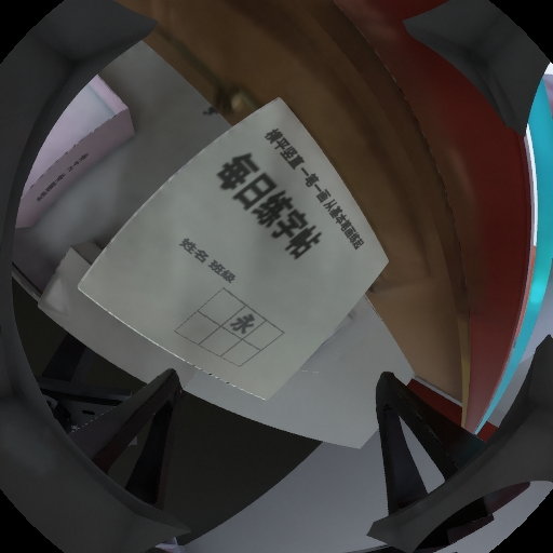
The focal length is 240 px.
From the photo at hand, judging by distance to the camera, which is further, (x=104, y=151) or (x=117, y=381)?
(x=117, y=381)

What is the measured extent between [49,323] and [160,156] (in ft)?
3.226

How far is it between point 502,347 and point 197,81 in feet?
1.194

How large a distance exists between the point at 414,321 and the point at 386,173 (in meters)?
0.276

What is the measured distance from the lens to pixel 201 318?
158 mm

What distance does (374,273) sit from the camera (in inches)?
8.98

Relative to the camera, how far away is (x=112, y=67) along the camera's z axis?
0.519 feet

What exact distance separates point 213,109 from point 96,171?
0.152 metres

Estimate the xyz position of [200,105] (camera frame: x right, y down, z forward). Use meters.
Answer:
(-0.090, -0.203, 0.224)

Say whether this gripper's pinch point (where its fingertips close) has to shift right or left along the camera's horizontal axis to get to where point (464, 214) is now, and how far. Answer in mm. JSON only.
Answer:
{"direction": "right", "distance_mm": 66}

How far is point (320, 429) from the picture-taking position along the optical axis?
462 millimetres

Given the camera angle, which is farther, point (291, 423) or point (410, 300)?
point (291, 423)

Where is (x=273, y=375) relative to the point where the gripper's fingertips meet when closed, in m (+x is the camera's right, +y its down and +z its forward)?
(-0.003, 0.040, 0.102)

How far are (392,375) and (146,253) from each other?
148 millimetres

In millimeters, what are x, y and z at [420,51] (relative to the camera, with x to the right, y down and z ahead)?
(35, -55, 32)

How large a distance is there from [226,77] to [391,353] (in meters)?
0.606

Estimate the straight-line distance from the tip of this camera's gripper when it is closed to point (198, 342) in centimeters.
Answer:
8.6

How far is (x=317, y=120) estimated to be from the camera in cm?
16.2

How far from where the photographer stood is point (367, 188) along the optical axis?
192mm

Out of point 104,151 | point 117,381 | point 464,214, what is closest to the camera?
point 464,214

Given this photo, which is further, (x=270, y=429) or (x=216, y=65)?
(x=270, y=429)

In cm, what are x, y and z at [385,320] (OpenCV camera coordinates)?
(22.0, 8.9, 44.8)

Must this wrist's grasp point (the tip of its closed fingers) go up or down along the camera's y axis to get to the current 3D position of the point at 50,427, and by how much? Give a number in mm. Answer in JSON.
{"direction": "up", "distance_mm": 37}

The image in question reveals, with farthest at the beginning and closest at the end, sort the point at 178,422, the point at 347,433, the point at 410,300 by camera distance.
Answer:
the point at 178,422 → the point at 347,433 → the point at 410,300

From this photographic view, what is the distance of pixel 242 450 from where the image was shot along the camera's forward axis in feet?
4.205

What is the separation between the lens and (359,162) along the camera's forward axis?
6.81 inches

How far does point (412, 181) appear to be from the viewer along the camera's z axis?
0.487ft
